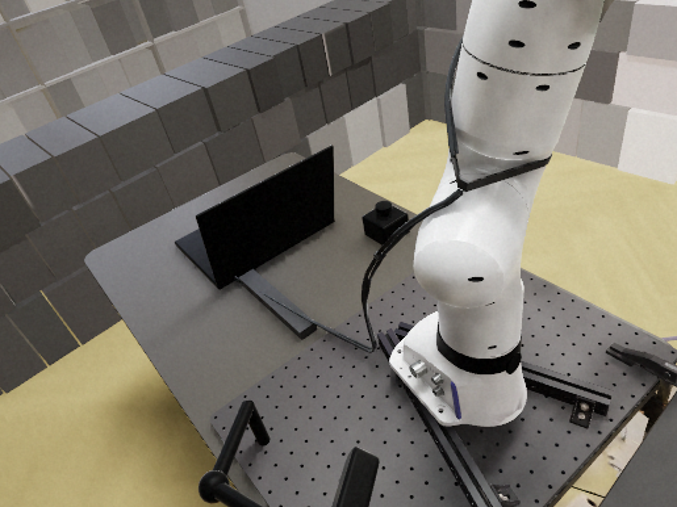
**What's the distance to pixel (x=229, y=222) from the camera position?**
42.5 inches

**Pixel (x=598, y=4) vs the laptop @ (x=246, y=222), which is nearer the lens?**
pixel (x=598, y=4)

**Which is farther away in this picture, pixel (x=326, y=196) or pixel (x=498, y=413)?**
pixel (x=326, y=196)

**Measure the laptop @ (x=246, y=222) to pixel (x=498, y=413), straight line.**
24.9 inches

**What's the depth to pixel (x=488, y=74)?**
17.7 inches

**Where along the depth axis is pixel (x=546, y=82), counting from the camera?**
17.3 inches

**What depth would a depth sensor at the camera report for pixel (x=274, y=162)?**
64.5 inches

